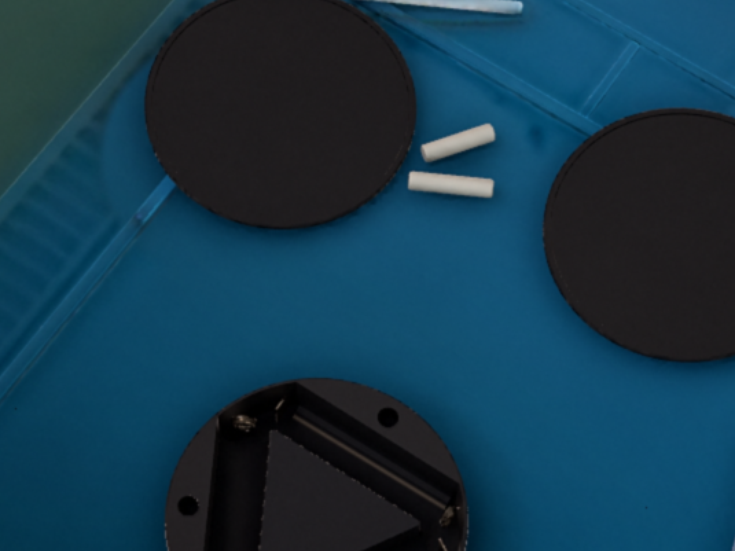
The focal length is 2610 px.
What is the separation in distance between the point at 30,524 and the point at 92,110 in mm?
110

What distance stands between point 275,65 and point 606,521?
140mm

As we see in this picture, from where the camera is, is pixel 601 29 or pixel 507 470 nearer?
pixel 507 470

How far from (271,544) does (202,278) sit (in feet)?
0.273

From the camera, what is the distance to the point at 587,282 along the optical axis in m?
0.619

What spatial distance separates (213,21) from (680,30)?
0.381 ft

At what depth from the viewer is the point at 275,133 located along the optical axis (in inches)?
24.99

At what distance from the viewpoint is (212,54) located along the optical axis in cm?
64.3

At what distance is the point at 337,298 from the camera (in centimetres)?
62.0

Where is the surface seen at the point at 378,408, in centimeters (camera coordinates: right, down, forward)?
(0.2, 3.0, 58.0)

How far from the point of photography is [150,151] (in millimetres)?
638

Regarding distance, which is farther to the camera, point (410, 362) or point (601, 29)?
point (601, 29)

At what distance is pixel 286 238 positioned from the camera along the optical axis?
62.7 centimetres

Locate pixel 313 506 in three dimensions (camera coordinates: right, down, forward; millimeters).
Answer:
(-12, 50, 569)

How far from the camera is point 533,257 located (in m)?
0.625

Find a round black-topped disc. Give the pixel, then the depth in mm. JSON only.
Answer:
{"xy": [368, 531], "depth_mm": 567}

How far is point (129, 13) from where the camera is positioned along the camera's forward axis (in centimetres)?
65.8

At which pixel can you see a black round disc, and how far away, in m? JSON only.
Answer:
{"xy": [697, 235], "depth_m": 0.623}
